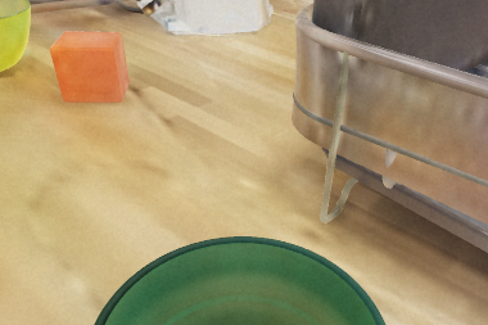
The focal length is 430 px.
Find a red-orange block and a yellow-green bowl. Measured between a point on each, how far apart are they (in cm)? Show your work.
Red-orange block: pixel (75, 52), depth ≈ 37.6 cm
Yellow-green bowl: pixel (3, 22), depth ≈ 40.7 cm
Difference in the image plane ≈ 9.1 cm
Depth difference = 40.7 - 37.6 = 3.1 cm
Straight-line distance = √(difference in the image plane² + depth difference²) = √(9.1² + 3.1²) = 9.6 cm
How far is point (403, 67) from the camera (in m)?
0.195
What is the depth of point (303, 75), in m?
0.246
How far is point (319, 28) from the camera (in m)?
0.223
